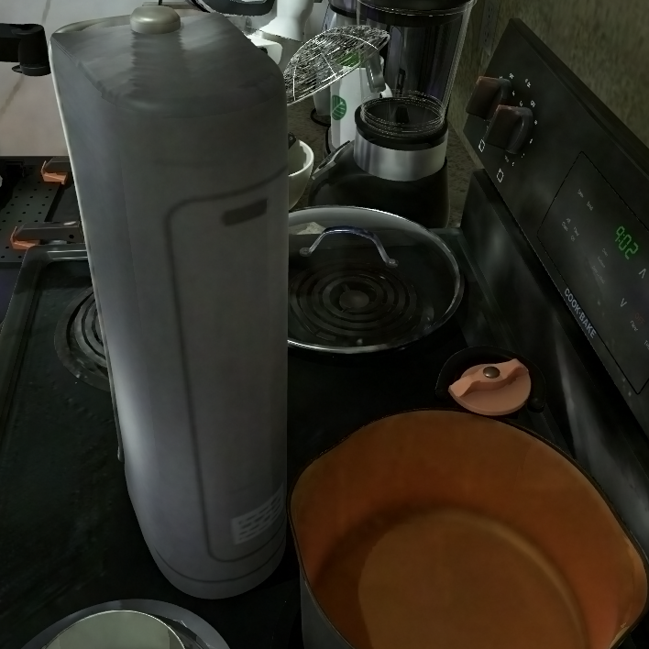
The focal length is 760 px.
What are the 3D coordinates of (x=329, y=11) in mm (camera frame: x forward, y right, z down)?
(1327, 9, -547)

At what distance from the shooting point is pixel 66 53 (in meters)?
0.43

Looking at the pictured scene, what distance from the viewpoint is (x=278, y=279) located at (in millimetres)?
469

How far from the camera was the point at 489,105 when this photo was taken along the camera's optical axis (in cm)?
85.4

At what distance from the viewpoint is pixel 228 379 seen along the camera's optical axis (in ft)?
1.58

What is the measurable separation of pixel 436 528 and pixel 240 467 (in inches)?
8.36

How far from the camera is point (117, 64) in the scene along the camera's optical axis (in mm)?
412

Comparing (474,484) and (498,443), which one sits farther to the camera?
(474,484)

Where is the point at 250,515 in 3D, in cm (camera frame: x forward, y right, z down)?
(56.8, -5.5, 14.3)

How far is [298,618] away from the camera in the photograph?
0.61 meters

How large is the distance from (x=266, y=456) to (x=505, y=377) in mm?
195

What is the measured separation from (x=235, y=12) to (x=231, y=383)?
2.314 ft

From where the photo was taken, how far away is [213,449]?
514 millimetres

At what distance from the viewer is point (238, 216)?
41.9 cm

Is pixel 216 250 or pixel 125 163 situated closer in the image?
pixel 125 163

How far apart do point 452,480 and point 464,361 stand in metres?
0.10

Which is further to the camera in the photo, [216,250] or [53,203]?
[53,203]
